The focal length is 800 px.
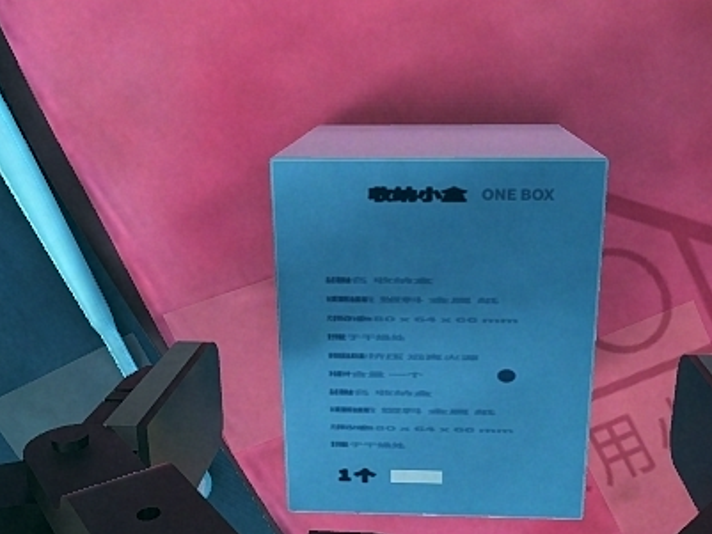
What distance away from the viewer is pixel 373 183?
16.8 centimetres

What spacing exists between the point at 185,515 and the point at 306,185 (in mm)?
97

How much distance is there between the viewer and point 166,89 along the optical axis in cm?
24.0

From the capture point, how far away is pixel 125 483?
0.293ft

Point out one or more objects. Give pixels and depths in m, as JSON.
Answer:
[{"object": "light blue cube", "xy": [446, 346], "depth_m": 0.176}]

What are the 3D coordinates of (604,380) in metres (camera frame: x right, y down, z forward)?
(0.079, 0.036, 0.251)

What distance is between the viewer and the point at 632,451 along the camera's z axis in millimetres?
257

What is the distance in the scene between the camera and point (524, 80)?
0.23m

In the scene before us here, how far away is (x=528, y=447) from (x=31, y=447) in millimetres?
112

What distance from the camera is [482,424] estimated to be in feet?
0.59

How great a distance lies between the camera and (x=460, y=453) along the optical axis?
18.3cm

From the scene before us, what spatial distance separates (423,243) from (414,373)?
0.03 metres

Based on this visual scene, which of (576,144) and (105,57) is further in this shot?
(105,57)

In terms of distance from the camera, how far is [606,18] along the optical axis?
0.22 m

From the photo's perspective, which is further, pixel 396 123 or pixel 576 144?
pixel 396 123

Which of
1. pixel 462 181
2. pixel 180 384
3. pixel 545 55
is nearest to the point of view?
pixel 180 384

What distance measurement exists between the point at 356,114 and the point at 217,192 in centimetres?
4.9

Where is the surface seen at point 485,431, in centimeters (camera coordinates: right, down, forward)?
(3.0, 3.8, 18.1)
